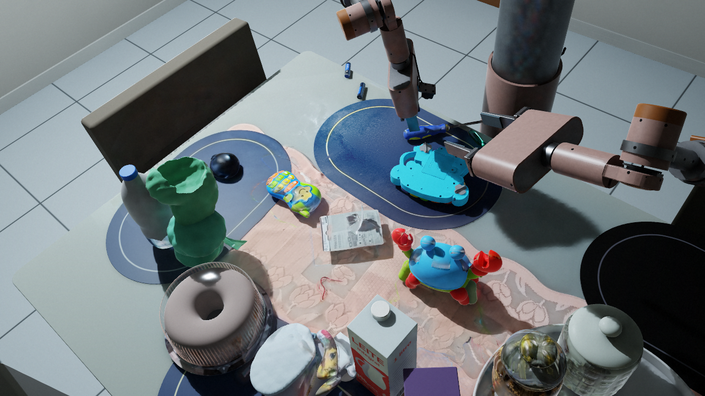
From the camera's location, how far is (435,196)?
1128 millimetres

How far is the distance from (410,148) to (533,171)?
51.7 cm

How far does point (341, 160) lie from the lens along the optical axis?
1.258 m

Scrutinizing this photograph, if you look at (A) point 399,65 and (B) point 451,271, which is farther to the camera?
(A) point 399,65

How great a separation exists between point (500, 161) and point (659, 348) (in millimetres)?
461

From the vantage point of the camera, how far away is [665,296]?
0.985 meters

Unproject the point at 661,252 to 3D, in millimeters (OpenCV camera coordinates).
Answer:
(580, 103, 1040)

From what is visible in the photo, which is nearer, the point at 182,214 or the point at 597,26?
the point at 182,214

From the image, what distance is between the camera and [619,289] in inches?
39.40

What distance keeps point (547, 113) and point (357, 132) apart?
1.866 feet

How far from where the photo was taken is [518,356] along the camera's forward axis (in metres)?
0.810

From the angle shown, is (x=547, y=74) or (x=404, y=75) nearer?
(x=404, y=75)

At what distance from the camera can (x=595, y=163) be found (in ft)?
2.273

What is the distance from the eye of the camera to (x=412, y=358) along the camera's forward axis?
0.863 m

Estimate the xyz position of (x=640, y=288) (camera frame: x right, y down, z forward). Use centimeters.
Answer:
(51.9, 16.3, 99.9)

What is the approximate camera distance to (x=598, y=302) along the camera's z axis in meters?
0.989

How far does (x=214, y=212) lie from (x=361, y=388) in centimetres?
42.2
